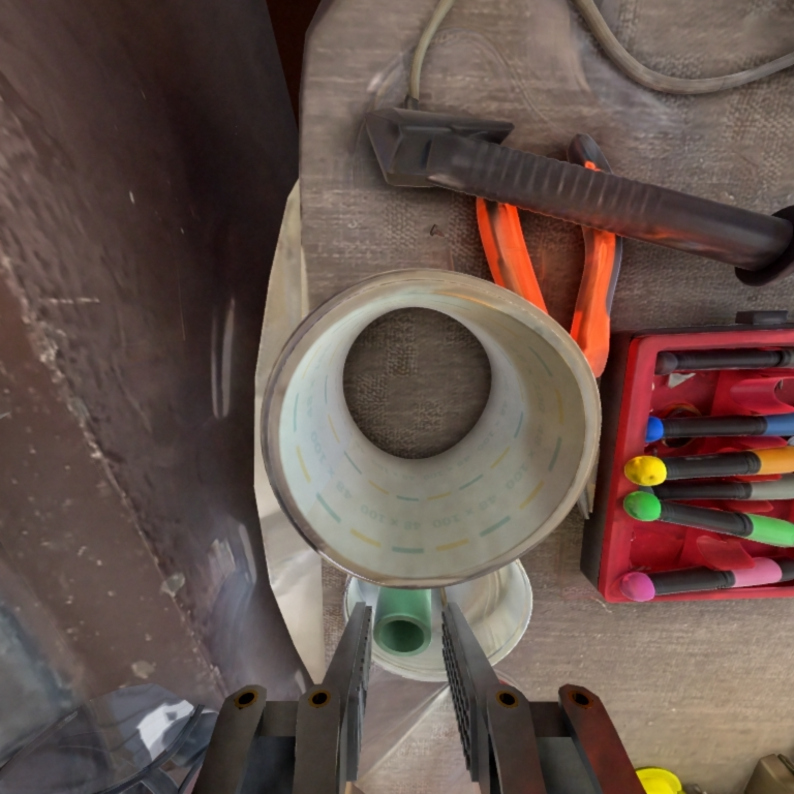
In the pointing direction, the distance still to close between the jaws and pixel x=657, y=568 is 0.03 metres.
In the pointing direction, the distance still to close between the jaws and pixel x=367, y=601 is 0.04 metres.
